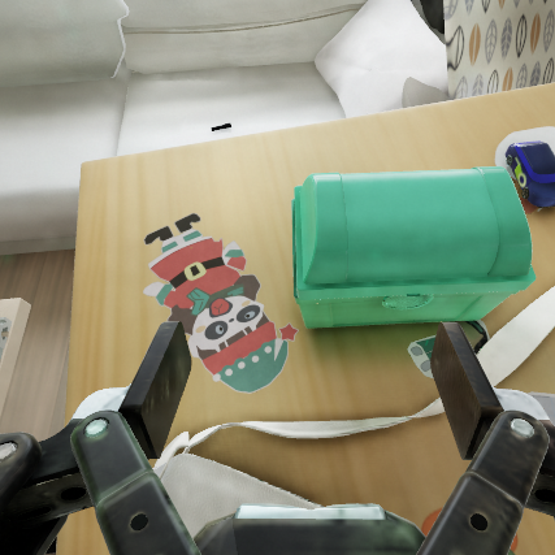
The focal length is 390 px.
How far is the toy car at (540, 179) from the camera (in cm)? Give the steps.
True span ≈ 6.3 cm
Edge pixels: (522, 142), (554, 206)
Apparent span = √((554 - 522)² + (206 - 142)²) = 72 px
Depth = focal length · true span / apparent span = 390 · 6.3 / 72 = 34.1 cm
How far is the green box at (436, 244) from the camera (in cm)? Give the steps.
True span ≈ 12.9 cm
Edge pixels: (292, 251), (531, 240)
Apparent span = √((531 - 292)² + (251 - 240)²) = 239 px
Depth = focal length · true span / apparent span = 390 · 12.9 / 239 = 21.1 cm
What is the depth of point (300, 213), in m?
0.245
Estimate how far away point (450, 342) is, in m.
0.121
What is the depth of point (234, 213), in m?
0.336
